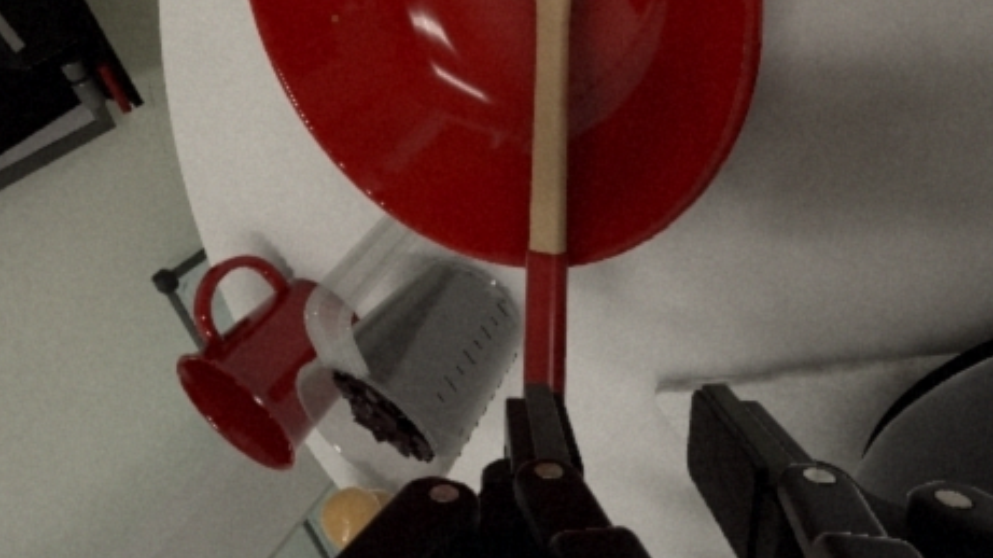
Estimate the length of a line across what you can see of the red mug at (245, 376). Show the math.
Physical size ≈ 12.8 cm
Opposite edges: (243, 454), (249, 254)
Apparent size = √((249 − 243)² + (454 − 254)²) = 200 px
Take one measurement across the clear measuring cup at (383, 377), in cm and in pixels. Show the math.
Physical size ≈ 11.0 cm
Opposite edges: (338, 454), (454, 258)
Apparent size = √((454 − 338)² + (454 − 258)²) = 228 px
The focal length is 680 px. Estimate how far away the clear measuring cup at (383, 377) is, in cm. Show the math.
Depth = focal length × physical size / apparent size = 680 × 11.0 / 228 = 32.8 cm
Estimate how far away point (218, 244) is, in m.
0.467
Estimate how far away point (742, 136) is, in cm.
22.1
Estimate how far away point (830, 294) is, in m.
0.237
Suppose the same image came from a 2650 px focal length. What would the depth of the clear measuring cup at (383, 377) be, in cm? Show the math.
Depth = focal length × physical size / apparent size = 2650 × 11.0 / 228 = 127.9 cm
